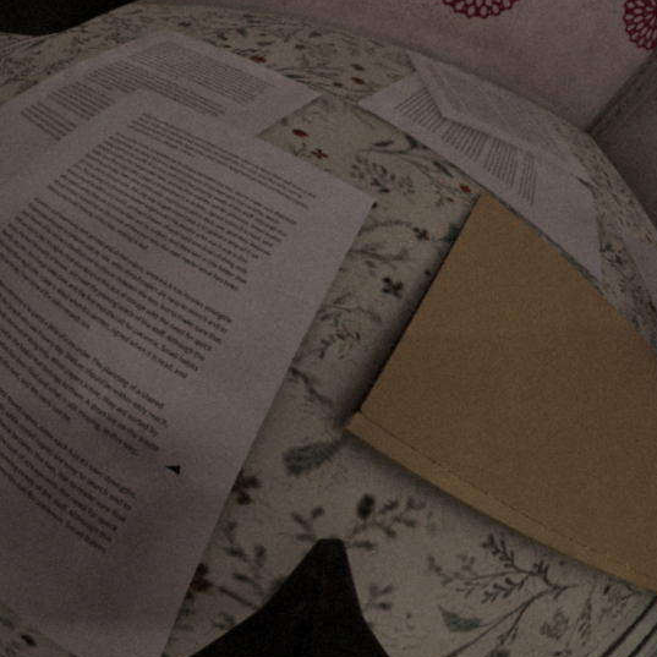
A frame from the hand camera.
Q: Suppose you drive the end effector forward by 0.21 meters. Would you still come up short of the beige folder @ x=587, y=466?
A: no
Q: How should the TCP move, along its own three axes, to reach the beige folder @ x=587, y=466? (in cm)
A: Move the gripper 14.2 centimeters right, 5.2 centimeters down and 9.6 centimeters forward.
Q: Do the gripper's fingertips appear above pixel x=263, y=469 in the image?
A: No.
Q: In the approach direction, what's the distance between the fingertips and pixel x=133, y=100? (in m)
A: Estimated 0.154 meters.
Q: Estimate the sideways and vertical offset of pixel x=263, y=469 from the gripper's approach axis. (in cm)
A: To line the gripper up with pixel x=263, y=469 in its own frame, it should move 3.4 centimeters left and 1.3 centimeters down.
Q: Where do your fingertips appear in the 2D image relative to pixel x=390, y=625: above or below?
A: The fingertips appear above pixel x=390, y=625 in the 2D image.
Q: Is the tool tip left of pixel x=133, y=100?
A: no
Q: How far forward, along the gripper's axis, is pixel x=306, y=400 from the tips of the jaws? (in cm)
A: Around 8.1 centimeters to go.
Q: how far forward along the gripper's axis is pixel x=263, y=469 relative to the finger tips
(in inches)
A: 2.2 inches forward.
